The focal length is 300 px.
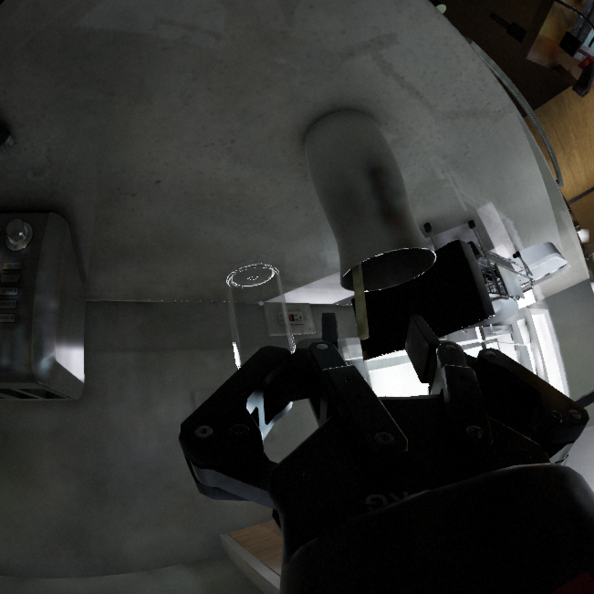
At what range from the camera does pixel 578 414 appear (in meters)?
0.065

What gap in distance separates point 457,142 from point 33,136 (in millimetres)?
461

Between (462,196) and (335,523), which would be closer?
(335,523)

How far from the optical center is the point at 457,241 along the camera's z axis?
43.1 cm

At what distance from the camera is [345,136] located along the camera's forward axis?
0.235 meters

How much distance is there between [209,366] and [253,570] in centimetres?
40.1

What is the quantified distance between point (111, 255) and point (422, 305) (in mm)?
505

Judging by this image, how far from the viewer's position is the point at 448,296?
17.16 inches

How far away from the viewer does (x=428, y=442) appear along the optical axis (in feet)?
0.234

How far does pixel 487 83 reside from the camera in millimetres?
212

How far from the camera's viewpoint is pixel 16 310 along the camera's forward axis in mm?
212

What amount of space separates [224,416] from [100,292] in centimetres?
54.9

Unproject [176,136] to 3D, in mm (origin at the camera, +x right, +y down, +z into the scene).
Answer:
(-116, -153, 245)

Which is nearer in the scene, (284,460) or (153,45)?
(284,460)

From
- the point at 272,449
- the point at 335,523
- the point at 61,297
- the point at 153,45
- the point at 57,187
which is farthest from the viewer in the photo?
the point at 272,449

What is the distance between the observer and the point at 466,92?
0.747 ft

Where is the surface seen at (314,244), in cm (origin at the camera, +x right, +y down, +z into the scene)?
(2.9, -8.8, 50.6)
